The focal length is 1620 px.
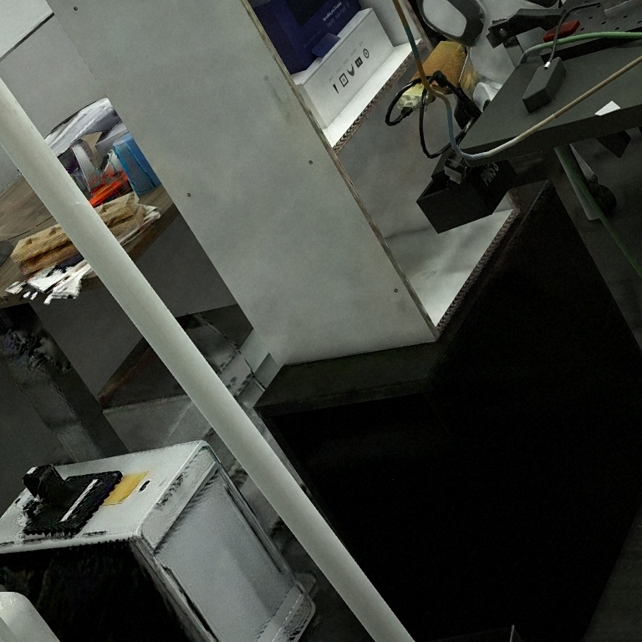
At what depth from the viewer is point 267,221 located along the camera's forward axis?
2217 mm

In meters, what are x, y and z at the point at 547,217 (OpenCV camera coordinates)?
(0.340, -0.155, 2.431)

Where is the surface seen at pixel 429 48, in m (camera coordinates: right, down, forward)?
(0.153, -0.387, 2.290)

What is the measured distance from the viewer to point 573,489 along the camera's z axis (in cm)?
237.0

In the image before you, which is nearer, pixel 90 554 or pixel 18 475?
pixel 90 554

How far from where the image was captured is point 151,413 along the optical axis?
295.9cm

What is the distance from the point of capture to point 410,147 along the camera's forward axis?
2.416 meters

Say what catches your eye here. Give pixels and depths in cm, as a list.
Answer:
- tan notched block (44, 243): 251.4 cm
- crumpled packaging (70, 272): 245.0 cm
- white plastic bag (84, 124): 280.7 cm
- black hub (549, 84): 158.8 cm
- small black box (445, 212): 225.2 cm
- white box (329, 100): 217.8 cm

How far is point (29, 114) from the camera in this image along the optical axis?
3.153 meters

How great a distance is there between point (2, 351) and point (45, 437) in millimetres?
395

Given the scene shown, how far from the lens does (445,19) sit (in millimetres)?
2007

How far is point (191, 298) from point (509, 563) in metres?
1.299

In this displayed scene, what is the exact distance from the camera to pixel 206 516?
2536mm

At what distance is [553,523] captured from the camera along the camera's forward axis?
2.315 m

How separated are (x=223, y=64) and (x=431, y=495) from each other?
26.69 inches

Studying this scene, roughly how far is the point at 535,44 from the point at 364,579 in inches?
23.67

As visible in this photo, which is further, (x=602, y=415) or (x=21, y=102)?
(x=21, y=102)
